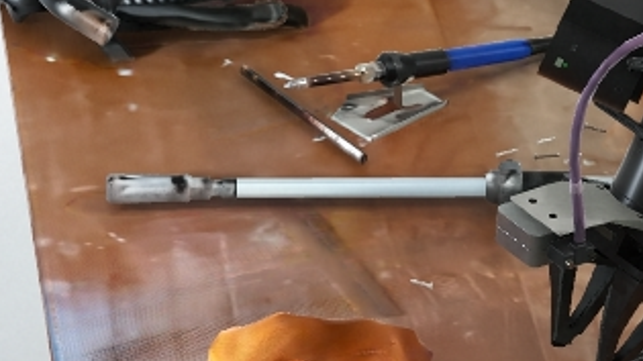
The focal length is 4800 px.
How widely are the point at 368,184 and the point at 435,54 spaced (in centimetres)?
14.7

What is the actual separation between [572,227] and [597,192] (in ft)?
0.17

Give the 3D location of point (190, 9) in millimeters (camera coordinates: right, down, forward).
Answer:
(-90, -119, 3325)

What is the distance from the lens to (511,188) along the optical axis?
3.13 m

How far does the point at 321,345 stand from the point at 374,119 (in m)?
0.36

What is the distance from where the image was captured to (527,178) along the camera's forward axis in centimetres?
313.8

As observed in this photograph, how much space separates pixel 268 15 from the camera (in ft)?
10.95

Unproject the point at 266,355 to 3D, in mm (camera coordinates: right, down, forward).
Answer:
(-33, 107, 2916)

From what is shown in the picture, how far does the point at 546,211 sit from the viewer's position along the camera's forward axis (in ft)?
9.44

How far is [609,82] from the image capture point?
9.466 feet

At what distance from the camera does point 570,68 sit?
9.475ft

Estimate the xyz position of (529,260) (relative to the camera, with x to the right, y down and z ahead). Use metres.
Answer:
(0.125, 0.048, 2.868)

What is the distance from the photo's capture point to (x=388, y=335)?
114.90 inches

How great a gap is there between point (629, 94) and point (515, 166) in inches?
10.36

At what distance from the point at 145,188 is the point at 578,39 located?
15.07 inches

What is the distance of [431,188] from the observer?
3.14 meters

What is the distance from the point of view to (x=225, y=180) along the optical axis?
3143 millimetres
